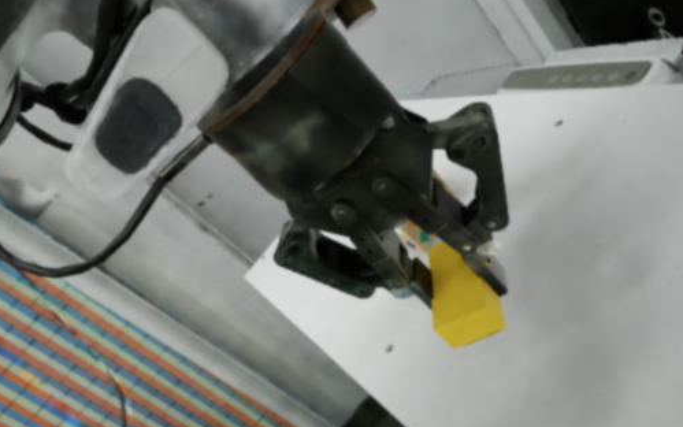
Along the viewing direction, how far away is the spot at (x=345, y=312) (cm)? A rough figure will do.
47

Tell me the distance between the camera and the yellow building block toy at (x=455, y=282). [cm] A rough figure will do.
30

If you stretched a string from the spot at (x=167, y=273) straight to the yellow building block toy at (x=455, y=282), how long would it be (cm)? A rough figure will do.
93

